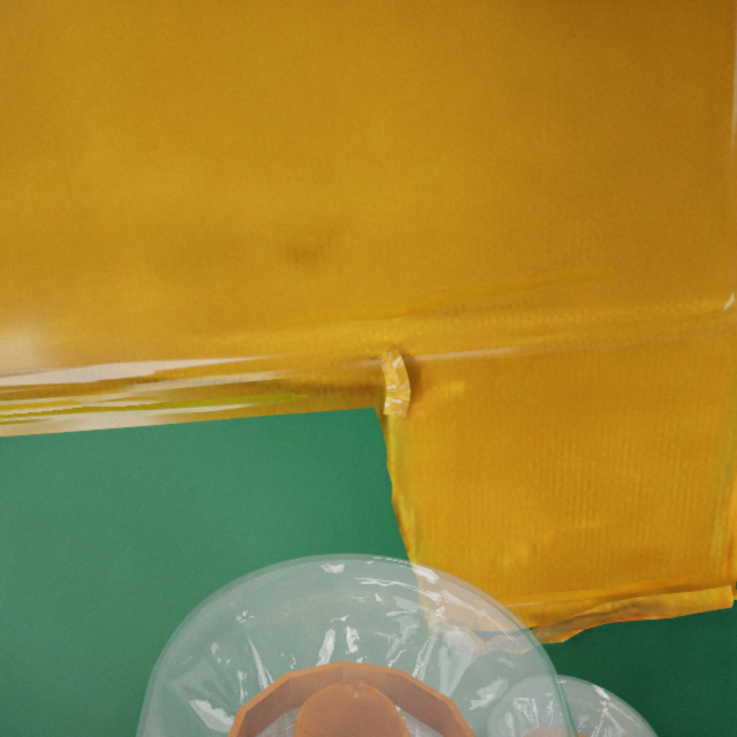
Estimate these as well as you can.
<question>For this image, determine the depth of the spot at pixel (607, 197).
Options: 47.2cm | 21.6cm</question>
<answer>21.6cm</answer>
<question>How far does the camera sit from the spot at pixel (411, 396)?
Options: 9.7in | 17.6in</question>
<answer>9.7in</answer>
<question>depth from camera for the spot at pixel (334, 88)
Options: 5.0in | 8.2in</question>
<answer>8.2in</answer>
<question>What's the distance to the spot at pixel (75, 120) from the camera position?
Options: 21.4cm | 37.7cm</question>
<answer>21.4cm</answer>
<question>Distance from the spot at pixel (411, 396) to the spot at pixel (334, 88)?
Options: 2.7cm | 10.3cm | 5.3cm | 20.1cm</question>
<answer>10.3cm</answer>
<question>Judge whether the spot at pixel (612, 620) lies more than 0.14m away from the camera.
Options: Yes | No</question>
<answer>Yes</answer>
